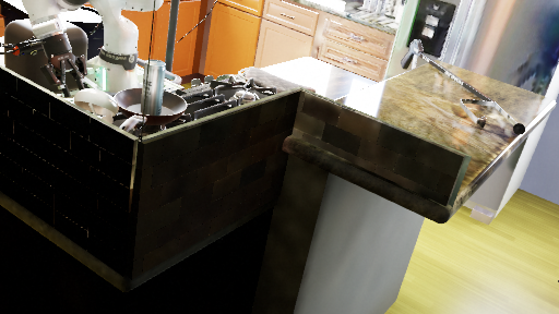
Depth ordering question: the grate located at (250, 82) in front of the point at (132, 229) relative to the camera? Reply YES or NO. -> NO
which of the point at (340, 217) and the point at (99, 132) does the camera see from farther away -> point at (340, 217)
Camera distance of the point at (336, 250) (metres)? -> 1.71
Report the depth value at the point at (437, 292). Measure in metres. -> 2.83
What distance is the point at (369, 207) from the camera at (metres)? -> 1.81
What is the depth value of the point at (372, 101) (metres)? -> 1.79
